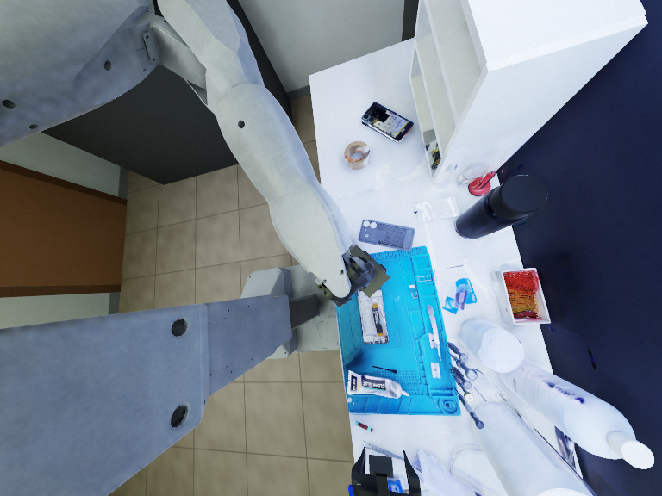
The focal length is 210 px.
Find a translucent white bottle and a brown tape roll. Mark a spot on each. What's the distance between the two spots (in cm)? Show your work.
Translucent white bottle: pixel (578, 406), depth ~ 33.1 cm
Brown tape roll: pixel (350, 151), depth ~ 69.2 cm
Difference in the image plane ~ 67.2 cm
Depth difference = 69.2 - 33.1 = 36.1 cm
Total distance = sqrt(difference in the image plane**2 + depth difference**2) = sqrt(67.2**2 + 36.1**2) = 76.3 cm
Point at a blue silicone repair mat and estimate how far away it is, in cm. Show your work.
Pixel: (415, 337)
Edge pixels: (381, 251), (405, 414)
Apparent span = sqrt((405 - 381)**2 + (414 - 251)**2) = 165 px
Real span ~ 45.8 cm
Distance from the camera = focal length * real span / apparent span = 210 * 45.8 / 165 = 58.3 cm
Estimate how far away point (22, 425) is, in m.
0.17
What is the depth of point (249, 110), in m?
0.28
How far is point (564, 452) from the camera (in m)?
0.47
